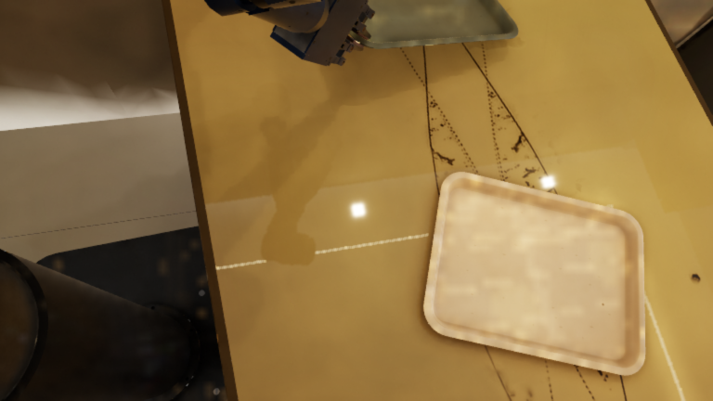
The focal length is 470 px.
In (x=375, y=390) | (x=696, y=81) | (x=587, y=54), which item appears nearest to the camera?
(x=375, y=390)

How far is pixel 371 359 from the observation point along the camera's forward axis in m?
0.587

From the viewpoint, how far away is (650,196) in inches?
28.38

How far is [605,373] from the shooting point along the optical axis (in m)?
0.621

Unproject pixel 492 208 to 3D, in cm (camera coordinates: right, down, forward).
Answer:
(19.6, 1.1, 67.6)

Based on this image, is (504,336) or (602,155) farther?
(602,155)

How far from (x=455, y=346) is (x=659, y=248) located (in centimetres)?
35.3

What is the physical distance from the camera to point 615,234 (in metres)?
0.689

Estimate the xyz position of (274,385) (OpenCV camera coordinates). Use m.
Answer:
(-0.099, 0.222, 0.562)

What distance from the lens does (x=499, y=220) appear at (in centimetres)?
67.1

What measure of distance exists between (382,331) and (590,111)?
0.492 metres

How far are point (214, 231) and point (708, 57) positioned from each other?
5.717ft

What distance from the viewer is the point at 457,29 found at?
721mm

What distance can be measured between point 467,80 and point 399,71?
11.0 centimetres

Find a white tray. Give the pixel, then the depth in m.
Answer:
(543, 278), 0.651 m

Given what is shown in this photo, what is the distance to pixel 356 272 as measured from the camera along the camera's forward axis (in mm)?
621

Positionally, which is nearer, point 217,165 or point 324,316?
point 324,316

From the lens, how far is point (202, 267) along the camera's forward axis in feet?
3.239
